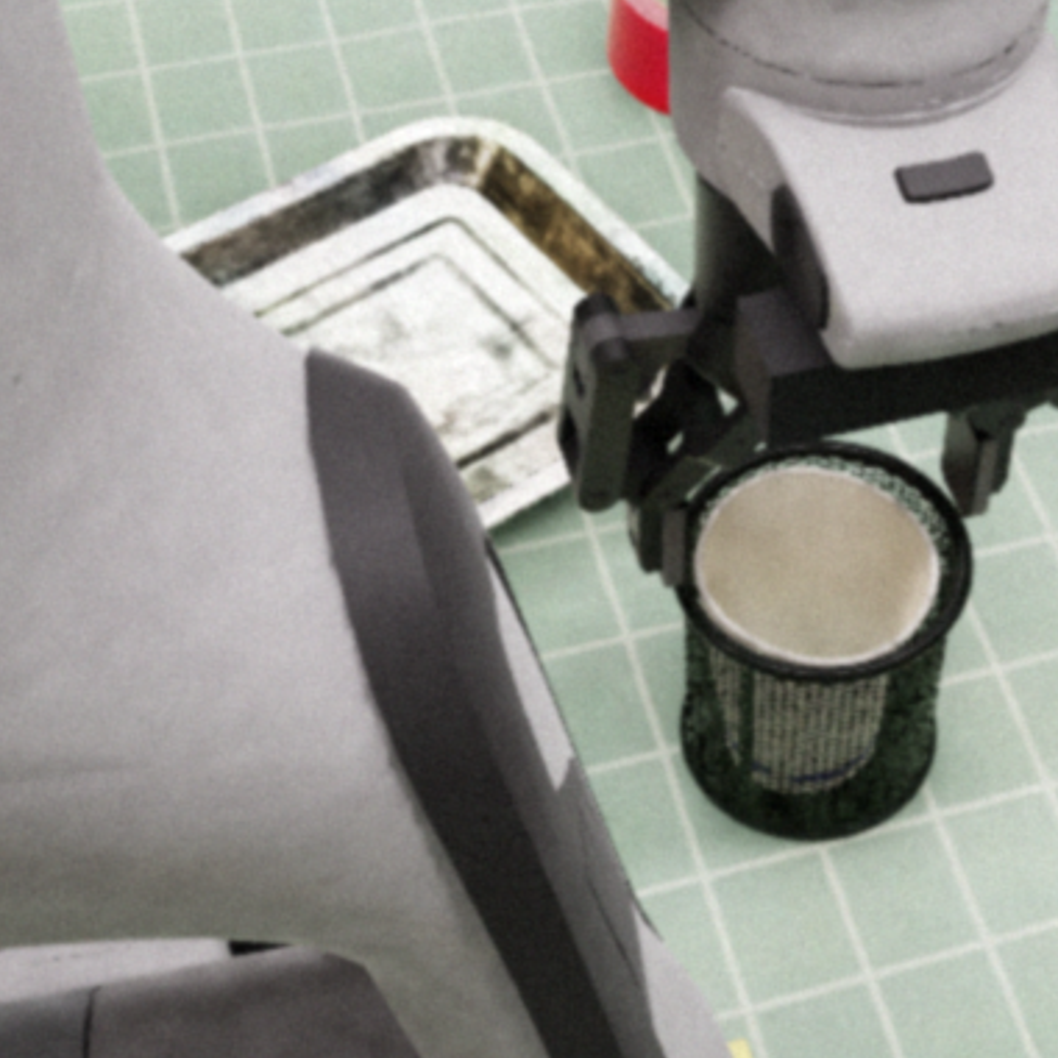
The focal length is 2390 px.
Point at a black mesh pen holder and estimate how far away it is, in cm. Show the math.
Location: (889, 780)
Edge pixels: (782, 840), (846, 442)
Size in the image = √((846 - 782)² + (840 - 442)²) = 403 px
Actual size ≈ 12.8 cm
Distance from the camera = focal length × actual size / size in the image = 2390 × 12.8 / 403 = 75.9 cm
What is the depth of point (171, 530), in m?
0.257
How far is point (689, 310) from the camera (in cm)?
62.1
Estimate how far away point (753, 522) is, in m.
0.745
